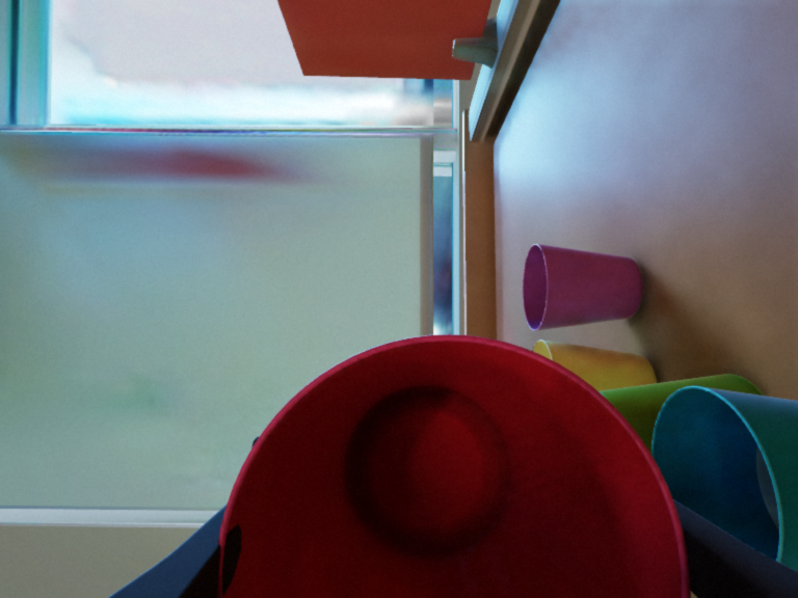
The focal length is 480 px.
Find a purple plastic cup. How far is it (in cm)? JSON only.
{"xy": [569, 286], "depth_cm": 39.2}
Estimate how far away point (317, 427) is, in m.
0.115
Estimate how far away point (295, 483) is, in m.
0.114
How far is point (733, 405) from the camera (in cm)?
17.3
